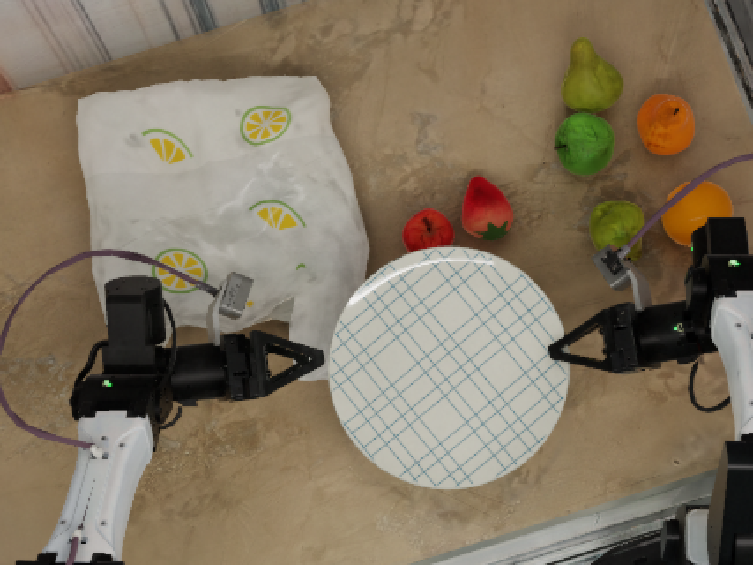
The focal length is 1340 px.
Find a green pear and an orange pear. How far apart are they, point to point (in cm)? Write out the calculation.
Green pear: at (598, 78), depth ≈ 155.1 cm
Orange pear: at (672, 126), depth ≈ 152.8 cm
Gap across the image ≈ 10.0 cm
Depth gap = 155.1 − 152.8 = 2.3 cm
Total distance = √(gap across the image² + depth gap²) = √(10.0² + 2.3²) = 10.3 cm
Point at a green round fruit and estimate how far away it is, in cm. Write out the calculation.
Location: (577, 152)
Edge pixels: (563, 121), (606, 165)
Size in the image = √((606 − 563)² + (165 − 121)²) = 62 px
Real size ≈ 7.1 cm
Depth = focal length × real size / size in the image = 1340 × 7.1 / 62 = 153.5 cm
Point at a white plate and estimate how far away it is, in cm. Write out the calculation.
Location: (461, 375)
Edge pixels: (448, 247), (448, 489)
Size in the image = 489 − 247 = 242 px
Real size ≈ 25.3 cm
Depth = focal length × real size / size in the image = 1340 × 25.3 / 242 = 140.1 cm
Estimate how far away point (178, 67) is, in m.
1.656
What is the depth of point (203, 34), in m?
1.664
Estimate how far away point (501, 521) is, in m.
1.519
